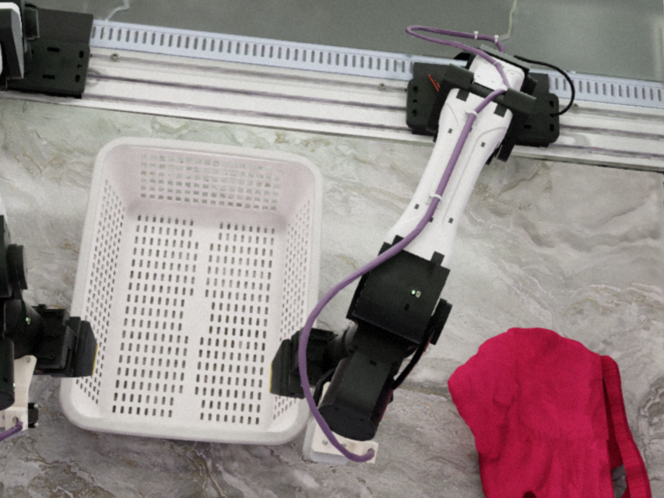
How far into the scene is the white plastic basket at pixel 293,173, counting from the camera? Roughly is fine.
1.5 m.
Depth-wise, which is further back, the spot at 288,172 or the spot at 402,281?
The spot at 288,172.
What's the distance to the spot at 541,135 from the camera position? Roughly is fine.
1.6 m.
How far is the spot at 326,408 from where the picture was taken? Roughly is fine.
1.1 m.
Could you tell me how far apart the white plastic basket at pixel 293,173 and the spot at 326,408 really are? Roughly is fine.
0.4 m.
